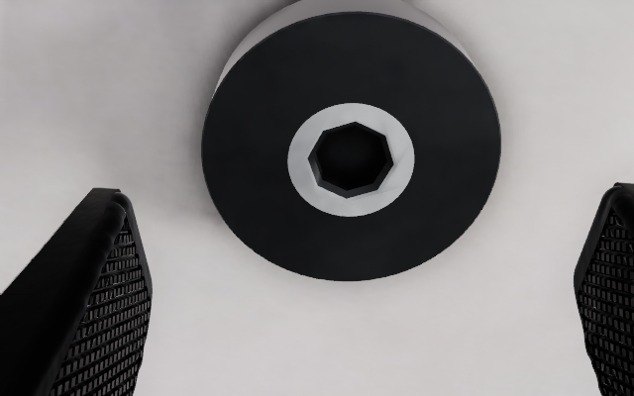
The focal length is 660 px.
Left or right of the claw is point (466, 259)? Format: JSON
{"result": "right"}
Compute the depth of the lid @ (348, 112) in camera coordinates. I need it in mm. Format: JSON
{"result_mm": 110}
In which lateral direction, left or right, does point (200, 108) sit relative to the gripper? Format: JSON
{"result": "left"}
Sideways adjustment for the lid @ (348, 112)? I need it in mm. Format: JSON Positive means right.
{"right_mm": -2}
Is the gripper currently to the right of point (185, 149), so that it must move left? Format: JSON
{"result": true}
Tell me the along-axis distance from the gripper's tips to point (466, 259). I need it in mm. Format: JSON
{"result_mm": 29}
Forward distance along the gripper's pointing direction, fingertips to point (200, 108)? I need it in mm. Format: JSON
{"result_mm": 37}
